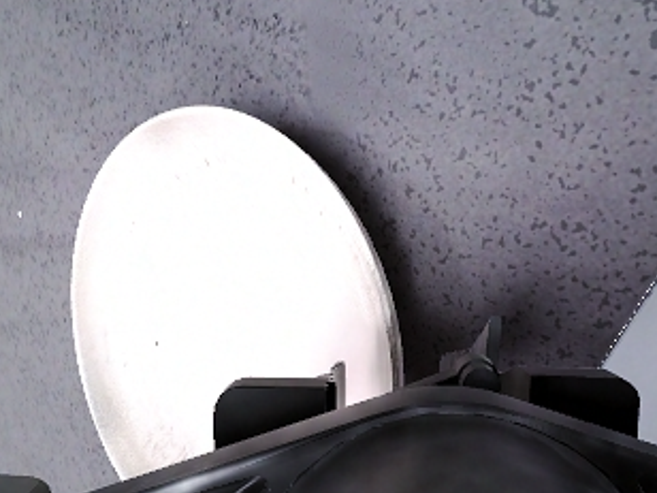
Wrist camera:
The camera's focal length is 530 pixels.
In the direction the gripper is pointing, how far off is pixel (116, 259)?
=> 4.3 inches ahead.
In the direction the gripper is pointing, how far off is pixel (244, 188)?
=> 2.7 inches ahead.
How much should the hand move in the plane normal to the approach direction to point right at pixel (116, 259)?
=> You'd move 5.3 inches to the left and 1.1 inches up.
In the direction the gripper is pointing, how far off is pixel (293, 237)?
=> 2.1 inches ahead.
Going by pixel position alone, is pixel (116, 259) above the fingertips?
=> Yes.
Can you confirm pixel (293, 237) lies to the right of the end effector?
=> No
